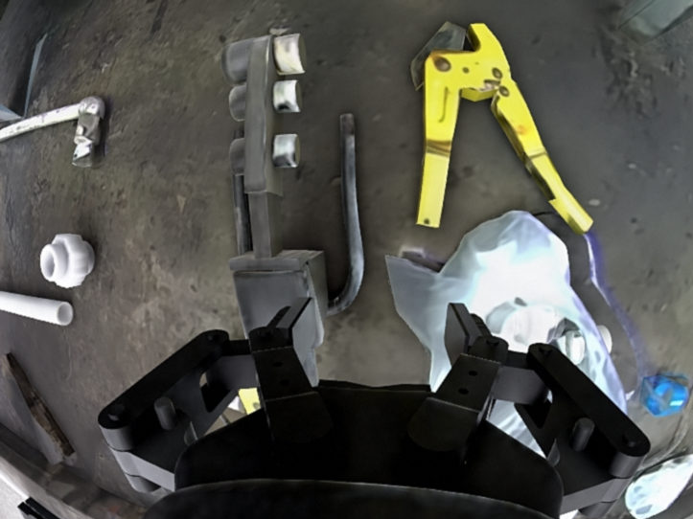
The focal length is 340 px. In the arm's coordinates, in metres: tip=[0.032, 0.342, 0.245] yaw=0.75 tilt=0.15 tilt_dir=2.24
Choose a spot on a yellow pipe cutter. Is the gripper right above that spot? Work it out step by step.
Yellow pipe cutter: pixel (488, 74)
Spot straight below the gripper: (381, 276)
Gap right in the picture: about 0.093 m
Gap up in the picture: about 0.192 m
Picture right, in the arm's axes = (cos(yaw), sin(yaw)) = (cos(0.75), sin(0.75)) = (0.732, 0.682)
Picture up, in the arm's axes = (-sin(yaw), cos(yaw)) = (-0.682, 0.732)
Move = gap right * picture right + gap up * picture up = 0.093 * (0.732, 0.682) + 0.192 * (-0.682, 0.732) = (-0.063, 0.204) m
Goal = tip + move = (0.032, 0.342) + (-0.063, 0.204) = (-0.031, 0.546) m
Distance to move = sqrt((-0.063)^2 + 0.204^2) = 0.214 m
Lined up (within 0.02 m)? 0.214 >= 0.02, so no
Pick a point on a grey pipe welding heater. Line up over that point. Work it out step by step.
Grey pipe welding heater: pixel (259, 146)
Spot straight below the gripper: (381, 276)
Gap right in the picture: about -0.074 m
Gap up in the picture: about 0.091 m
Picture right, in the arm's axes = (cos(yaw), sin(yaw)) = (cos(0.75), sin(0.75)) = (0.732, 0.682)
Picture up, in the arm's axes = (-sin(yaw), cos(yaw)) = (-0.682, 0.732)
Move = gap right * picture right + gap up * picture up = -0.074 * (0.732, 0.682) + 0.091 * (-0.682, 0.732) = (-0.116, 0.016) m
Goal = tip + move = (0.032, 0.342) + (-0.116, 0.016) = (-0.084, 0.358) m
Distance to move = sqrt((-0.116)^2 + 0.016^2) = 0.117 m
Already lined up (within 0.02 m)? 0.117 >= 0.02, so no
